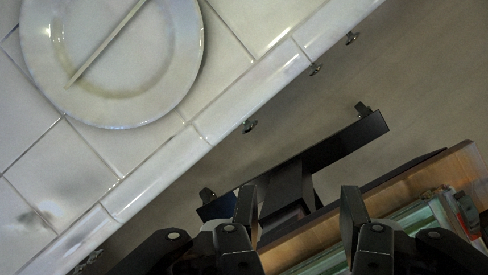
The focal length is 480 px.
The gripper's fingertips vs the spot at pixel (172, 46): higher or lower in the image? lower
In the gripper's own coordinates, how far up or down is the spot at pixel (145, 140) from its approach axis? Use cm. down 9.2
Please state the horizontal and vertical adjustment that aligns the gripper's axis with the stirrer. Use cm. left 18.7, up 4.3
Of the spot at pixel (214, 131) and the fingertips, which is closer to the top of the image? the spot at pixel (214, 131)
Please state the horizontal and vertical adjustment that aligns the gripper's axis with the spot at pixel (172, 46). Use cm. left 13.4, up 1.8
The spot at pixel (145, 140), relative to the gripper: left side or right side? left
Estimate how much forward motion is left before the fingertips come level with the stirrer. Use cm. 36.8
